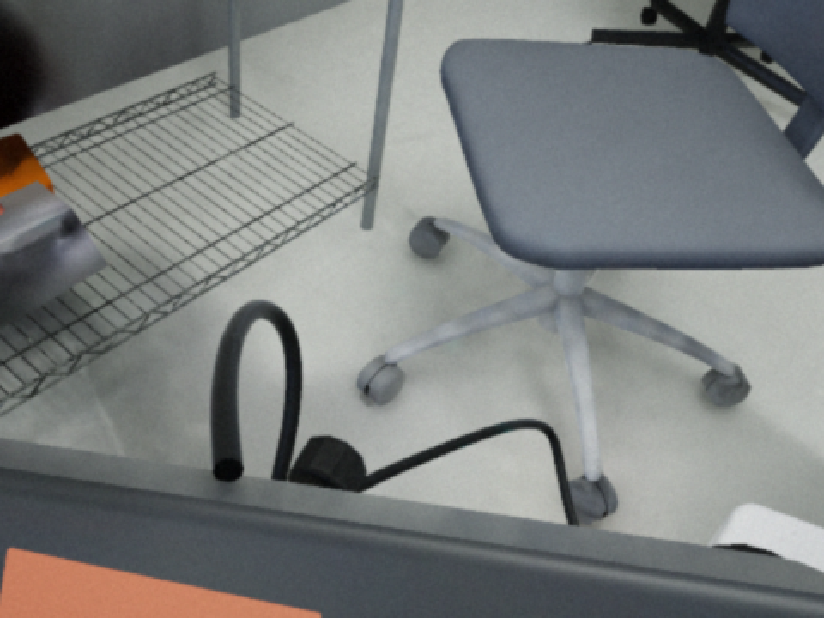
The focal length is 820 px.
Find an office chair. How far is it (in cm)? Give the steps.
Pixel: (682, 184)
Edge pixels: (444, 51), (774, 269)
Size in pixels = √((774 − 444)² + (269 − 51)²) = 396 px
Real size ≈ 54.8 cm
Depth = focal length × real size / size in pixels = 820 × 54.8 / 396 = 113.5 cm
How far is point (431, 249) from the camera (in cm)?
156.8
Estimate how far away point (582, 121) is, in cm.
111.3
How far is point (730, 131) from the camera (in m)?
1.151
